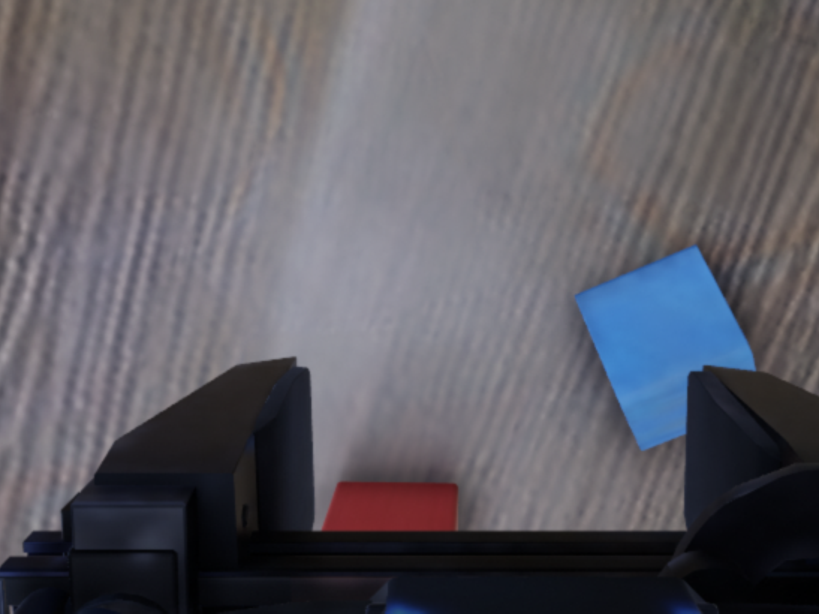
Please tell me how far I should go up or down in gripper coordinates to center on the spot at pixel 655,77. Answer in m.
The gripper should go 0.053 m up.
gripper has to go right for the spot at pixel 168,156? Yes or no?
No
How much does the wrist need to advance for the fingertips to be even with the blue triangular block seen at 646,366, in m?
0.072 m from the fingertips.
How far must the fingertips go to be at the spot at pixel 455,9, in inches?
4.4 in away.
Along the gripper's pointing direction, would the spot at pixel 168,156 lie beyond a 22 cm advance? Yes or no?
No
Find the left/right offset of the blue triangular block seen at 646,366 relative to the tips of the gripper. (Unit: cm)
3.6 cm to the right, roughly.
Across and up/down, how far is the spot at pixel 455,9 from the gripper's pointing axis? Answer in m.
It's 0.004 m to the left and 0.067 m up.
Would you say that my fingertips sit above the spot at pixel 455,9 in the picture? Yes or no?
No.
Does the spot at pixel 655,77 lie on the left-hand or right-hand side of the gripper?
From what I can see, right.
